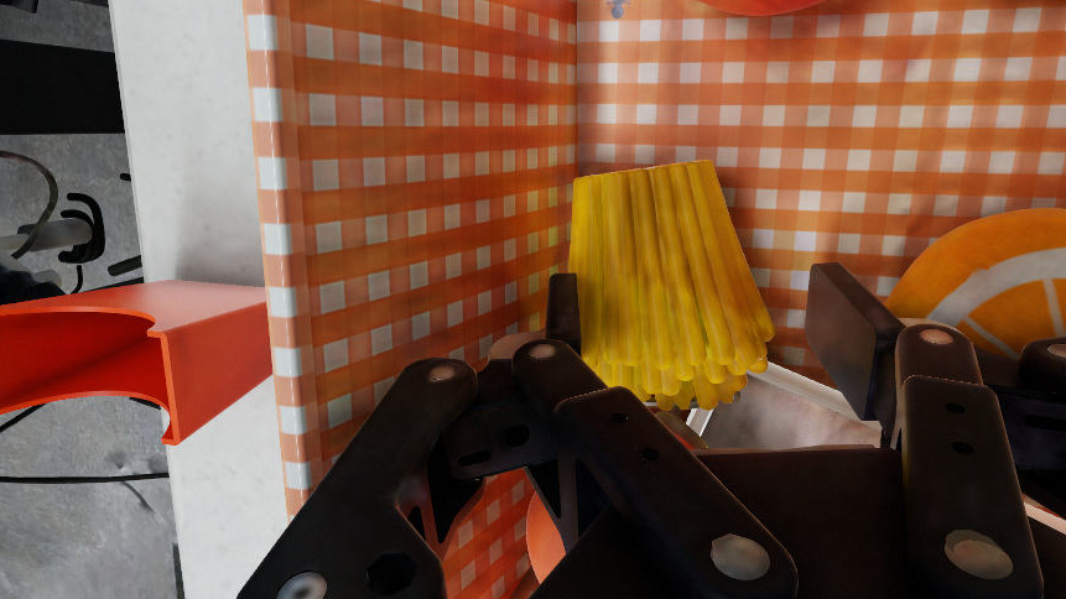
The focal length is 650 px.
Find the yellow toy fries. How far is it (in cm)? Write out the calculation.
Pixel: (702, 301)
Edges: (649, 167), (689, 409)
Apparent size = √((689 − 649)² + (409 − 167)²) = 245 px
Actual size ≈ 6.3 cm
Depth = focal length × actual size ÷ apparent size = 650 × 6.3 ÷ 245 = 16.7 cm
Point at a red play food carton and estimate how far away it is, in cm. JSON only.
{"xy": [63, 337], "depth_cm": 20.8}
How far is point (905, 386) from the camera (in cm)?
10.0
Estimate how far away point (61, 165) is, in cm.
138.3
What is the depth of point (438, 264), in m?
0.137
